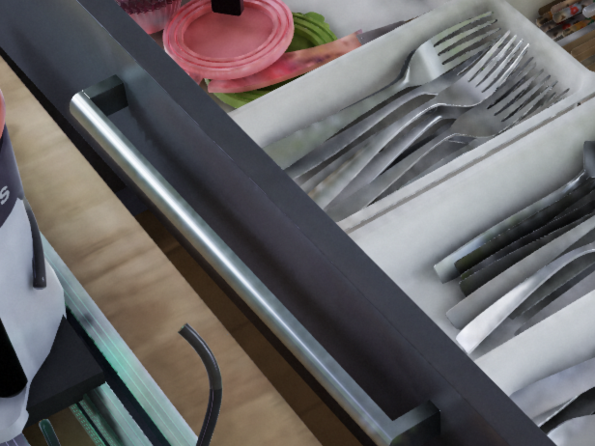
Report the point-to-point distance between the spoon near (485, 322) and the fork near (293, 147).
[1] 0.09 m [2] 0.19 m
2

Let me know the depth of point (526, 24).
[1] 2.09 m [2] 5.12 m [3] 1.33 m [4] 3.27 m
3

Could you check if the spoon near (485, 322) is closer to the camera than 0.5 m?
[1] Yes [2] No
2

How far off is point (127, 381) from whoever took this picture?
[1] 2.31 m [2] 1.10 m [3] 0.52 m
2

i need the depth for the fork near (293, 147)
[1] 1.31 m [2] 0.61 m
1

What depth would a depth sensor at the camera report for point (385, 26)?
[1] 0.74 m [2] 2.56 m [3] 4.76 m [4] 1.38 m
4

What's the range from the camera to point (397, 206)?
[1] 2.63 m [2] 1.25 m [3] 5.52 m
2

